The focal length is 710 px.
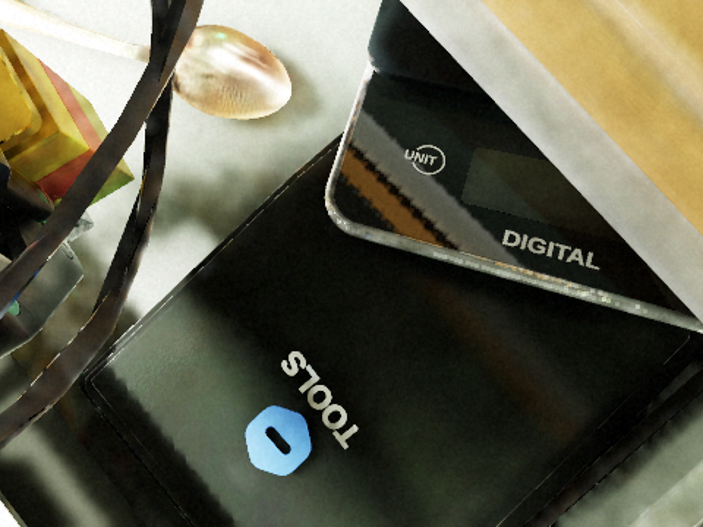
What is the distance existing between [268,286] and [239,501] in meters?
0.072

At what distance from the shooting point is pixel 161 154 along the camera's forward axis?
0.145 meters

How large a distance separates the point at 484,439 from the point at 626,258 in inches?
2.87

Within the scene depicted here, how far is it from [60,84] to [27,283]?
0.408 feet

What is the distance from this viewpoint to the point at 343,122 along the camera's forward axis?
0.886 feet

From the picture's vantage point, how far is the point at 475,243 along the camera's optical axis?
221mm

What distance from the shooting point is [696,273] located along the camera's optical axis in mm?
163

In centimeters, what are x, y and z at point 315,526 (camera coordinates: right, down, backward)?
(-1.2, 8.6, -23.2)

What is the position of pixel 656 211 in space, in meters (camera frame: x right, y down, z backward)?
(0.068, -0.012, -0.158)

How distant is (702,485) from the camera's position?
0.641ft

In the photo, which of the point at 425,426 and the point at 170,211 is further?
the point at 170,211

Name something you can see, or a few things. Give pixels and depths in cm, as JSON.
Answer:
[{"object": "spoon", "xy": [218, 66], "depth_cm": 27.4}]

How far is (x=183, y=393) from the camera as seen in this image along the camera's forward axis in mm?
238

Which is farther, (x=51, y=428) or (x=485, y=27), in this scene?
(x=51, y=428)

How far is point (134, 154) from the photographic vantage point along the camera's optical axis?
273mm

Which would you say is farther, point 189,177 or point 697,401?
point 189,177

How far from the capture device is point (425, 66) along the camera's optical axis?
22.6 cm

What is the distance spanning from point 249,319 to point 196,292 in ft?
0.068
